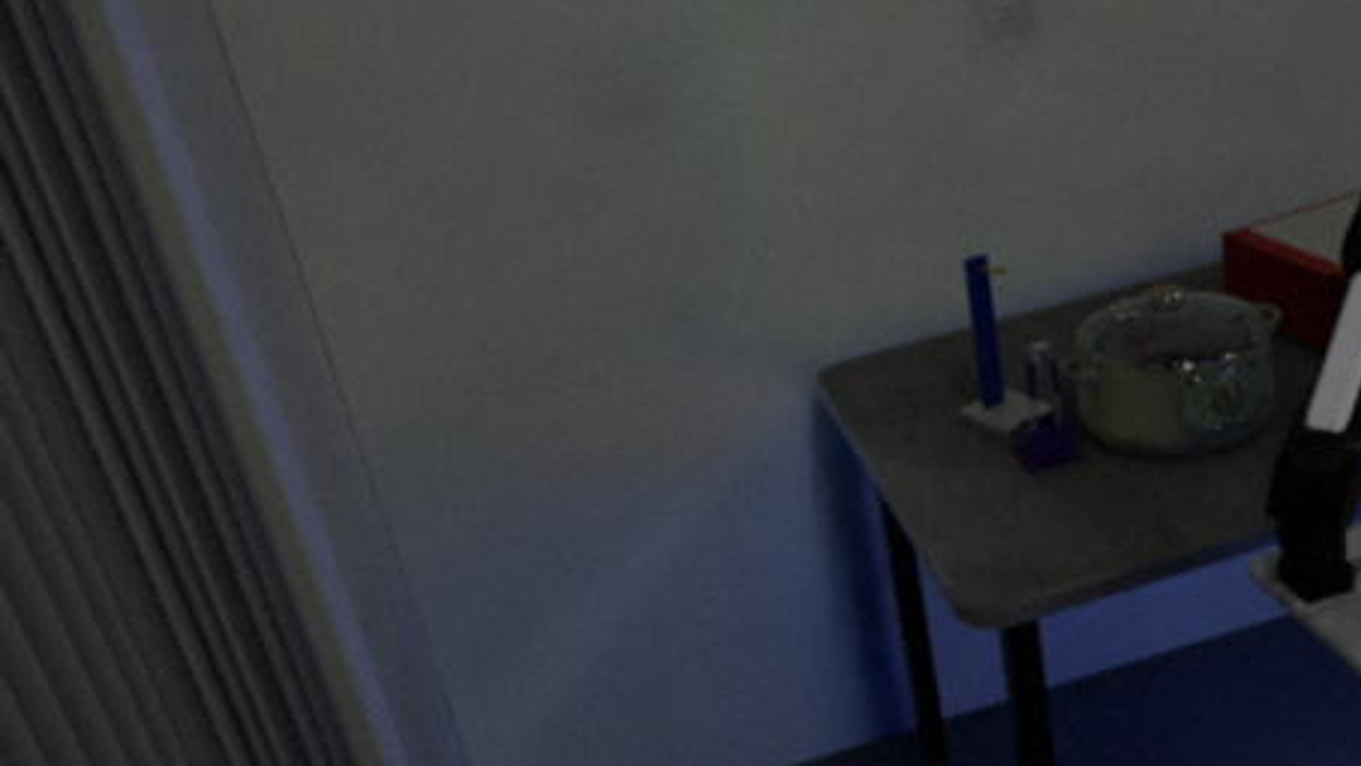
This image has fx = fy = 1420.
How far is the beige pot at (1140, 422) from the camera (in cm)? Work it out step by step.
True size: about 24.5 cm
Edges: (1079, 408), (1273, 368)
Size in pixels = sqrt((1273 - 1079)^2 + (408 - 368)^2) = 198 px
Depth = focal length * true size / size in pixels = 1420 * 24.5 / 198 = 175.7 cm
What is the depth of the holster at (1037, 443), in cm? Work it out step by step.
True size: about 8.3 cm
Edges: (1012, 450), (1071, 436)
Size in pixels = sqrt((1071 - 1012)^2 + (450 - 436)^2) = 61 px
Depth = focal length * true size / size in pixels = 1420 * 8.3 / 61 = 193.2 cm
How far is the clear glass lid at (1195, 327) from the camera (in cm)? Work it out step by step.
True size: about 23.1 cm
Edges: (1079, 327), (1264, 327)
Size in pixels = 1264 - 1079 = 185 px
Depth = focal length * true size / size in pixels = 1420 * 23.1 / 185 = 177.3 cm
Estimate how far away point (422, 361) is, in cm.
212.9
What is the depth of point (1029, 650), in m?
1.708
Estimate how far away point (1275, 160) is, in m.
2.330
